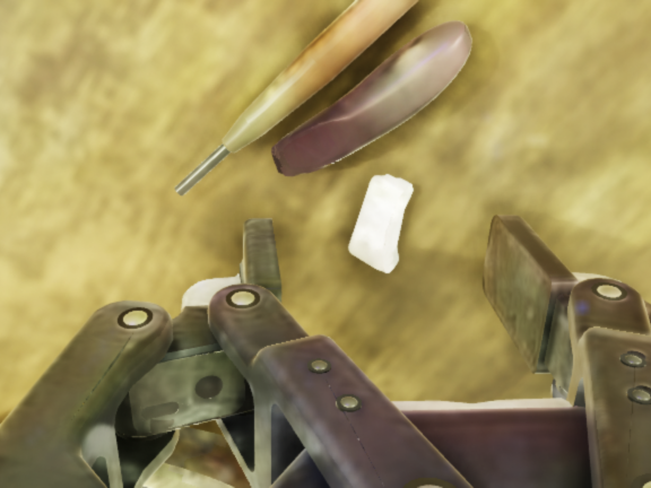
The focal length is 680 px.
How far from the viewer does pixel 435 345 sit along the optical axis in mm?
189

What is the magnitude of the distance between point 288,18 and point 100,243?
0.234 ft

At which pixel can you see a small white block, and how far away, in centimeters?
(378,244), 16.7 centimeters

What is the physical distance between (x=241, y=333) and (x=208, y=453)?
4.7cm

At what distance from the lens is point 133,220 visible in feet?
0.54

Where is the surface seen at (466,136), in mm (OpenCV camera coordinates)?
(33, -26, 165)

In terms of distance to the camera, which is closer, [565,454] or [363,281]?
[565,454]

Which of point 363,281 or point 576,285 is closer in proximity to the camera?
point 576,285

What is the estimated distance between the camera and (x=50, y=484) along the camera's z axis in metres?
0.08

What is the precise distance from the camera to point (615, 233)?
0.591ft

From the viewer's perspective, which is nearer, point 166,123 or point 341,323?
point 166,123

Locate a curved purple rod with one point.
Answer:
(357, 115)

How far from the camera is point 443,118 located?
163 millimetres

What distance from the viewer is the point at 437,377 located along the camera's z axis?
0.636ft

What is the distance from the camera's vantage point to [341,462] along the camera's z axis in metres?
0.08

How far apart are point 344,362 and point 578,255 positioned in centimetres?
10.8

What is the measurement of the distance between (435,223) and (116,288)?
0.273 ft

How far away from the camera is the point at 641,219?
0.588 ft

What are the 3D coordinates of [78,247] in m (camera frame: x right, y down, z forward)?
(-0.062, 0.001, 0.167)
